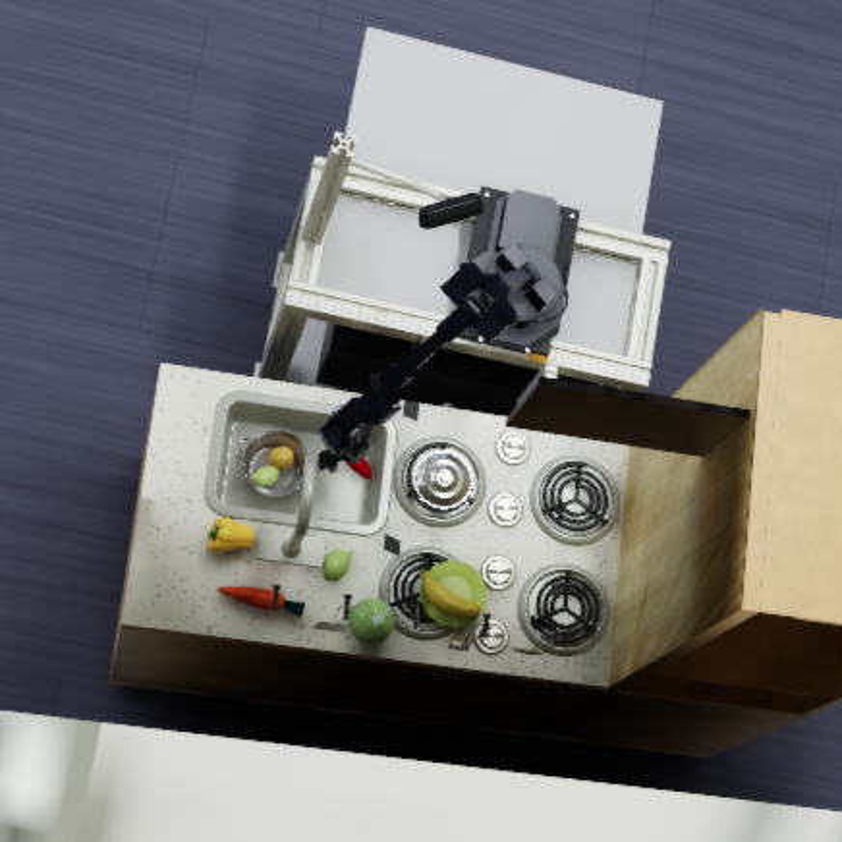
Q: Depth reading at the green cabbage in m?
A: 3.17 m
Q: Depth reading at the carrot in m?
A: 3.16 m
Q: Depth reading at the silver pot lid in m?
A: 3.26 m
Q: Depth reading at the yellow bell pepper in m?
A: 3.17 m
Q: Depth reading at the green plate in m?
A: 3.25 m
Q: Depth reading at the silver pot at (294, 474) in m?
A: 3.31 m
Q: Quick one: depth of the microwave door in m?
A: 2.79 m
